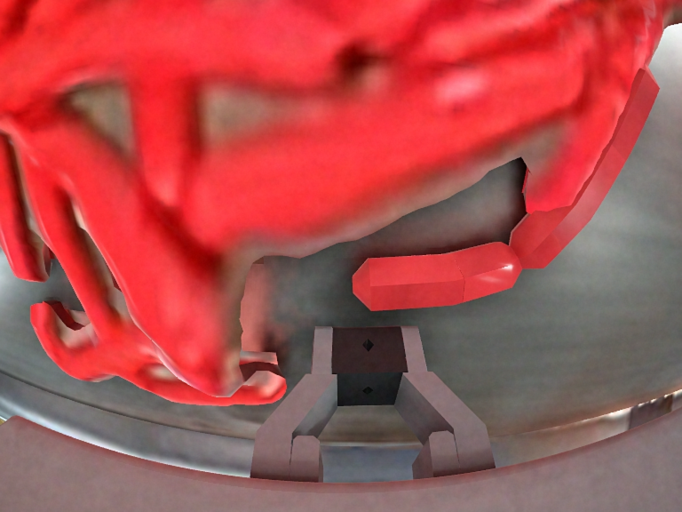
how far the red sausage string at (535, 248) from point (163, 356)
approx. 10.6 cm

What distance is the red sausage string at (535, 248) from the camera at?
approx. 7.7 cm

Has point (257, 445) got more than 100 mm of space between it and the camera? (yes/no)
no

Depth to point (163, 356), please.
approx. 8.6 cm

